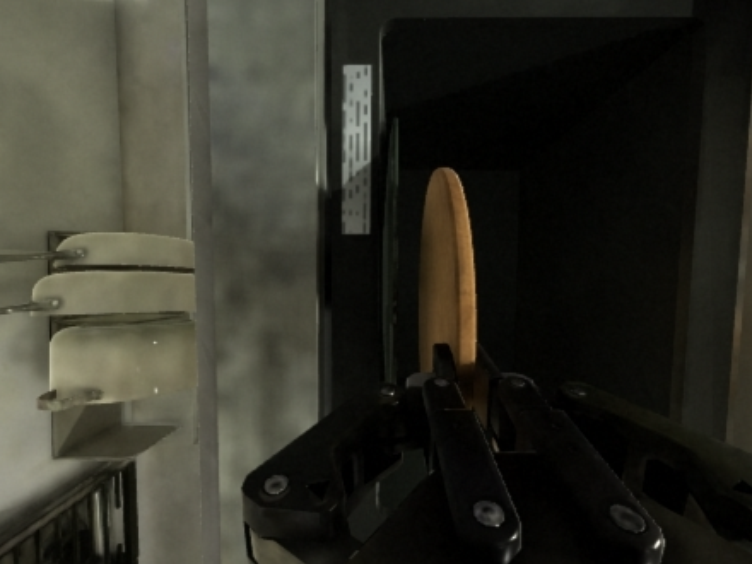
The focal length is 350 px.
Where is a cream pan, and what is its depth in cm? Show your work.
Position in the image: (170, 286)
Opposite edges: (71, 271), (73, 314)
Span in the image = √((73 - 71)² + (314 - 271)²) = 43 px
Real span ≈ 6.9 cm
Distance = focal length × real span / span in the image = 350 × 6.9 / 43 = 56.2 cm
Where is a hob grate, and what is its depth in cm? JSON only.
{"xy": [14, 546], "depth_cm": 56.6}
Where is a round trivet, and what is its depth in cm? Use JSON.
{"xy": [458, 265], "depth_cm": 14.7}
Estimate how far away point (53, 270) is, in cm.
66.6
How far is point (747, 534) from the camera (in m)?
0.07
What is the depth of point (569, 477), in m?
0.08
